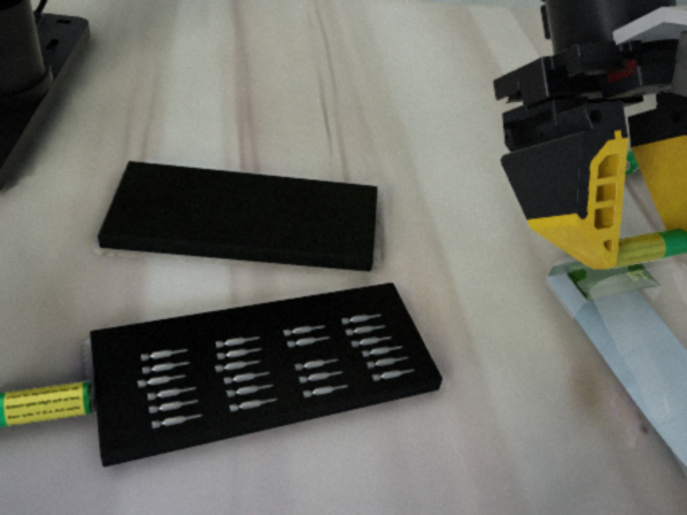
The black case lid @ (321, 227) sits 14.8 inches from the camera.
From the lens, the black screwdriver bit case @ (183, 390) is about 11.5 inches away.
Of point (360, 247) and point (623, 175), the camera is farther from point (360, 247).
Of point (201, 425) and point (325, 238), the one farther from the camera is point (325, 238).
